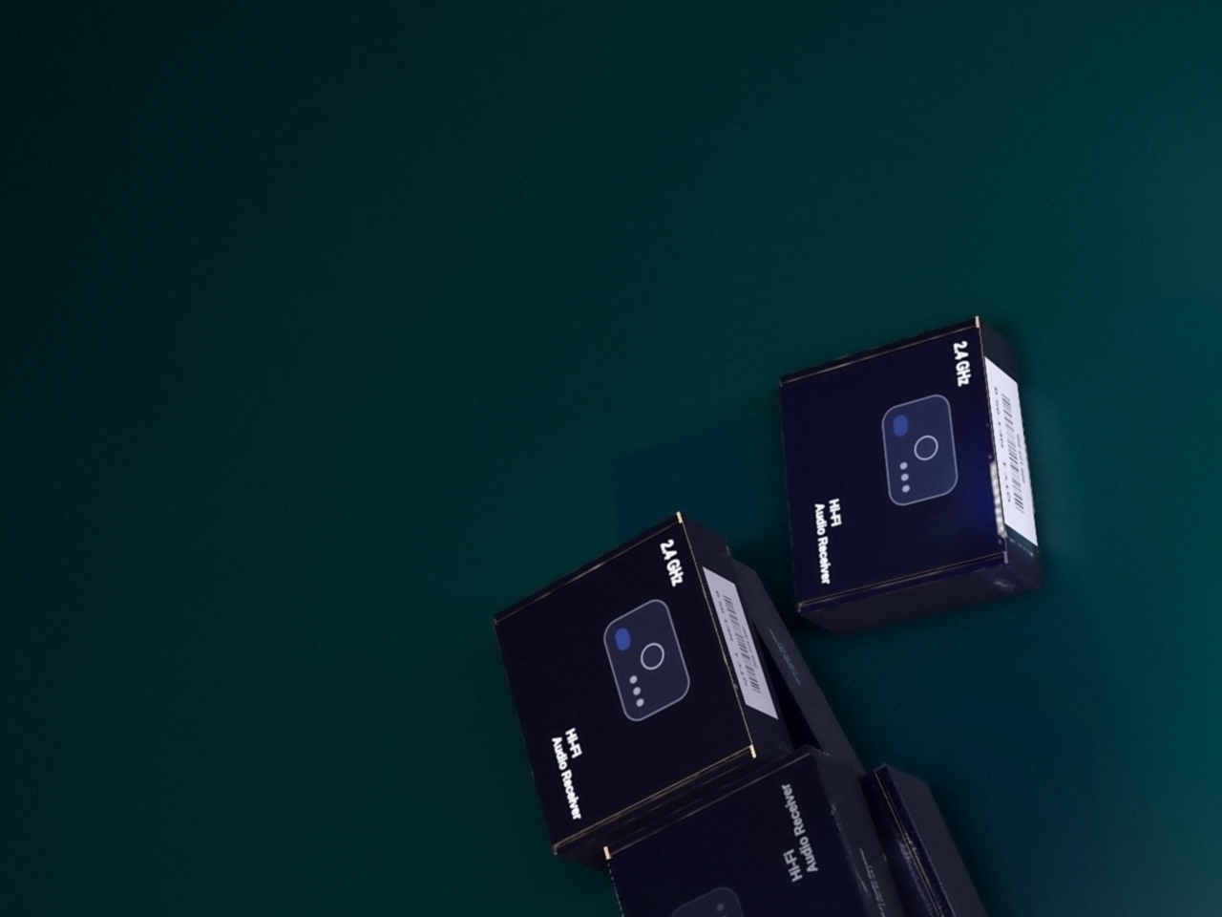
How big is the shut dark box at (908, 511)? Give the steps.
Actual size ≈ 11.3 cm
Edge pixels: (888, 343), (922, 616)
Size in pixels = √((922 − 888)² + (616 − 343)²) = 275 px
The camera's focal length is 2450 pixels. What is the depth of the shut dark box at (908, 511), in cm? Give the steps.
Distance = focal length × actual size ÷ size in pixels = 2450 × 11.3 ÷ 275 = 100.7 cm
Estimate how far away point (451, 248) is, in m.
1.202
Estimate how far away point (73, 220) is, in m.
1.363
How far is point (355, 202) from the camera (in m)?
1.248
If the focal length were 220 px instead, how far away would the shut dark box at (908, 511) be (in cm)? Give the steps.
Distance = focal length × actual size ÷ size in pixels = 220 × 11.3 ÷ 275 = 9.0 cm
